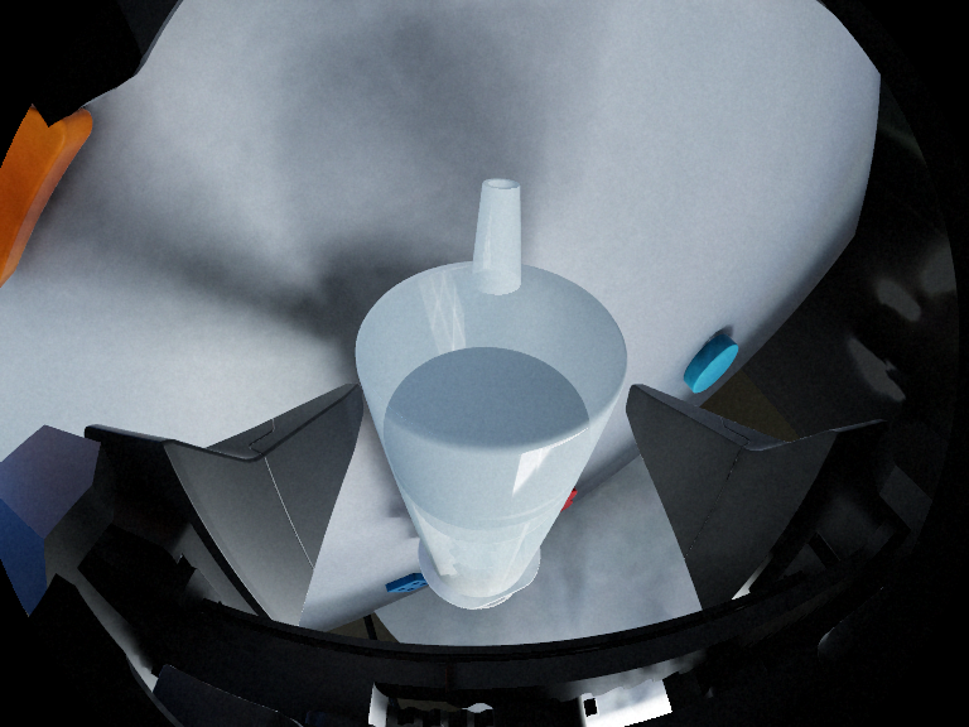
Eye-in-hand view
sideways alignment to the blue round block @ <716, 360>	6.9 inches right
point <575, 111> sideways distance from gripper	0.9 inches right
point <729, 59> lateral side relative to the gripper	right
end effector centering move for point <592, 456>	3.7 inches right and 5.3 inches down
tool tip to the blue round block @ <716, 360> along axis	4.4 inches
